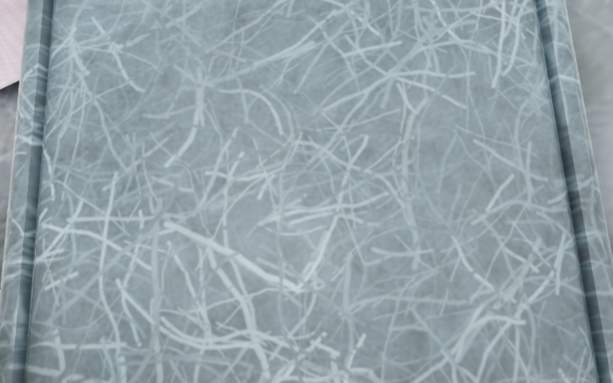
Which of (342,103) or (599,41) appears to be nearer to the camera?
(342,103)

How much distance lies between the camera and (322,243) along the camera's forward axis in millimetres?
66

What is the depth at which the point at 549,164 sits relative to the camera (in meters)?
0.068

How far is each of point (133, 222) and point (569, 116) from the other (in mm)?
46

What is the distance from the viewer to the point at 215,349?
6.4cm

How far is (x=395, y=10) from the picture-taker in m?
0.074

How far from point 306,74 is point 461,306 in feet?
0.095

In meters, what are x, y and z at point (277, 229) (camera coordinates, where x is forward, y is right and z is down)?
(0.067, -0.003, 0.004)

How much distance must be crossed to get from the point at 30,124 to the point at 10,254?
0.014 meters

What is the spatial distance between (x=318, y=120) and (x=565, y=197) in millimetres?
26

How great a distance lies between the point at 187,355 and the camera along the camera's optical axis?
2.52 inches

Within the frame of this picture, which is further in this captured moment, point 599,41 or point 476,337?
point 599,41

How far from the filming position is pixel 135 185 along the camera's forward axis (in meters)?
0.070

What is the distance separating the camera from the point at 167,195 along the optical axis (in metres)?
0.069

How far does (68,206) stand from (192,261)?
0.015 m

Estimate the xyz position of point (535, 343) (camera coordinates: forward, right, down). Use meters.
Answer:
(0.063, 0.021, 0.014)

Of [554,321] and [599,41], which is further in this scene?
[599,41]

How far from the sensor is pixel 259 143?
7.0 cm

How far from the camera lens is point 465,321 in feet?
0.208

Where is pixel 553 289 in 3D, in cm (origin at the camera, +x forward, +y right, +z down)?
(6.4, 2.4, 0.9)
